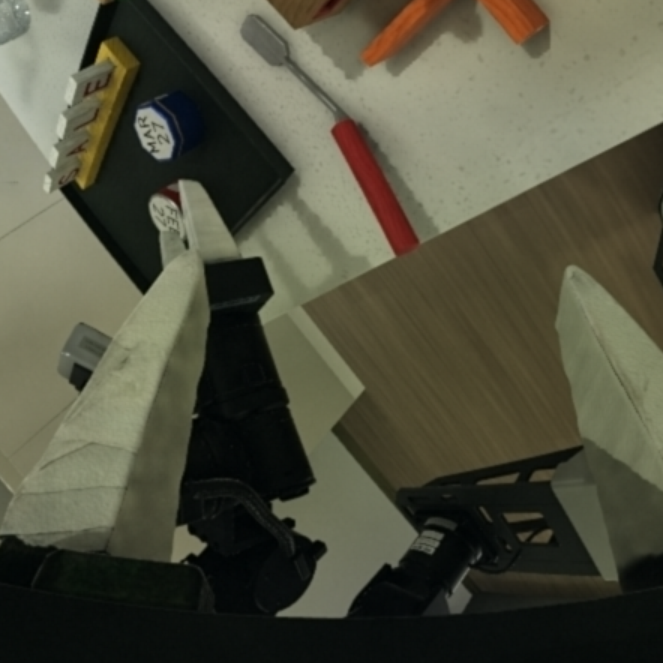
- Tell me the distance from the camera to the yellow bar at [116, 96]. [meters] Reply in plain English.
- Maybe 0.491m.
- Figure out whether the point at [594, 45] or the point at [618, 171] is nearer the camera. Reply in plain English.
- The point at [594, 45] is closer.
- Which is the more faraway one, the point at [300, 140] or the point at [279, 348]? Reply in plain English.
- The farther one is the point at [279, 348].
